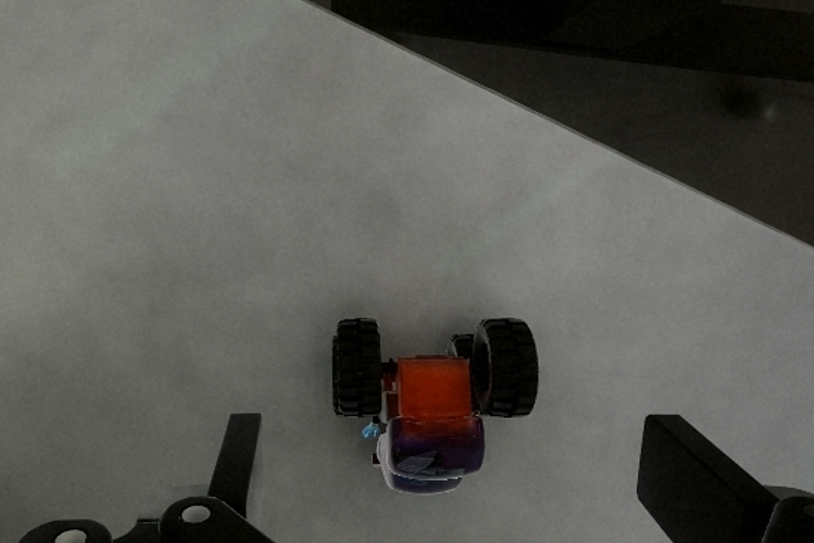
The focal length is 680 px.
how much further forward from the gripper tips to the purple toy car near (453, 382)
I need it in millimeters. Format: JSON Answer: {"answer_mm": 18}
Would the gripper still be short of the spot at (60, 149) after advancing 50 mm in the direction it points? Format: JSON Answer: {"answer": true}
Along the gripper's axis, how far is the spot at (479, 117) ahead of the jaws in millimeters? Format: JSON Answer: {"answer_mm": 87}
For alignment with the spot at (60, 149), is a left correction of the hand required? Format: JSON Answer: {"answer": true}
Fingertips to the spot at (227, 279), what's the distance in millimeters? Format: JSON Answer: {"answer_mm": 102}
